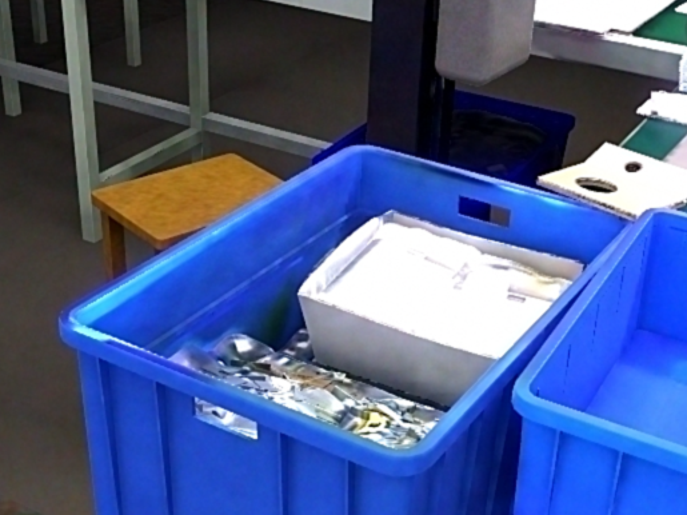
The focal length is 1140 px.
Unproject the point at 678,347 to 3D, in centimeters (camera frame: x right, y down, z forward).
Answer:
(43.1, 11.6, 145.6)

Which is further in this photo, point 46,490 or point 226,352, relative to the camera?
point 46,490

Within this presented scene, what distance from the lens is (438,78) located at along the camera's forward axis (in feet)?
6.072

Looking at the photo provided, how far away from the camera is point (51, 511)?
6.795ft

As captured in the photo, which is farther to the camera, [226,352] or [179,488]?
[226,352]

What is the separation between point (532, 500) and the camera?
111.4 cm

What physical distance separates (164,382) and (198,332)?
11.01 inches

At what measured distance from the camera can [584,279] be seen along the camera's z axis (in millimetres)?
1304

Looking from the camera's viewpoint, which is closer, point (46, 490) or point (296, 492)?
point (296, 492)

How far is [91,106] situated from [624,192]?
66.47 inches

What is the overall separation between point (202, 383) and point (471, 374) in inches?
15.10

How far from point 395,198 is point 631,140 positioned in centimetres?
38.2

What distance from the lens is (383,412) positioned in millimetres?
1290

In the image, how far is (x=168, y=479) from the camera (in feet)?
3.943

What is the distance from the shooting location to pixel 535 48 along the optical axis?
2.147 meters

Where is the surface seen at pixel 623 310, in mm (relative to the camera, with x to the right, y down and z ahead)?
(342, 64, 1384)

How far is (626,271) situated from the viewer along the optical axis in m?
1.343
